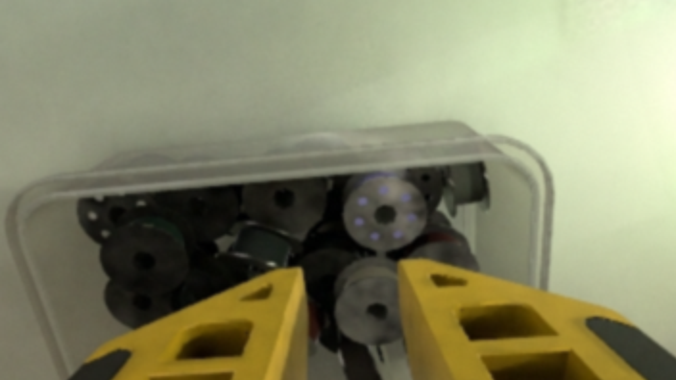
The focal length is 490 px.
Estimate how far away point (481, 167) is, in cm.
12.0
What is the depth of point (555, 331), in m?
0.063
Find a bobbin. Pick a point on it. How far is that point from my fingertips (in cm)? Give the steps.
Where the fingertips would meet: pixel (351, 286), depth ≈ 9.7 cm
Bobbin: pixel (402, 200), depth ≈ 12.3 cm
Forward = object depth − fingertip depth = 12.3 − 9.7 = 2.6 cm
Right of the fingertips ≈ 1.4 cm
Down from the fingertips ≈ -1.3 cm
Distance = √(forward² + right² + down²) = √(2.6² + 1.4² + (-1.3)²) = 3.2 cm
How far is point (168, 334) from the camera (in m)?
0.070
